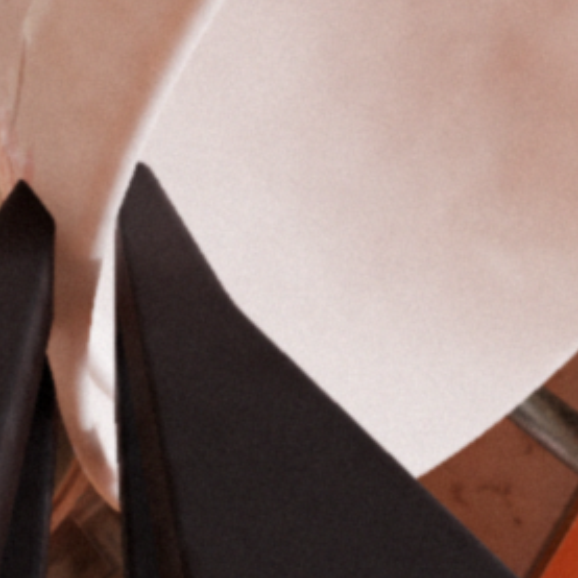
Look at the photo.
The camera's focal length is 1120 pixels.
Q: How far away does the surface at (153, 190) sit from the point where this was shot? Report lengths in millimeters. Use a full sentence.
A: The surface at (153, 190) is at a depth of 105 millimeters.
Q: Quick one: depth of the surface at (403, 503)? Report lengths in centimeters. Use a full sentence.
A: In this image, the depth of the surface at (403, 503) is roughly 6 centimeters.
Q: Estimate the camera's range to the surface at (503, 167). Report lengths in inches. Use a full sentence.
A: The camera is separated from the surface at (503, 167) by 7 inches.
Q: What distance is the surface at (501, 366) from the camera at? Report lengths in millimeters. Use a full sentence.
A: The distance from the camera to the surface at (501, 366) is 179 millimeters.
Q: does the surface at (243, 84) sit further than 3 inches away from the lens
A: yes
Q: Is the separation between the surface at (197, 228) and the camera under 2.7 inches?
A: no
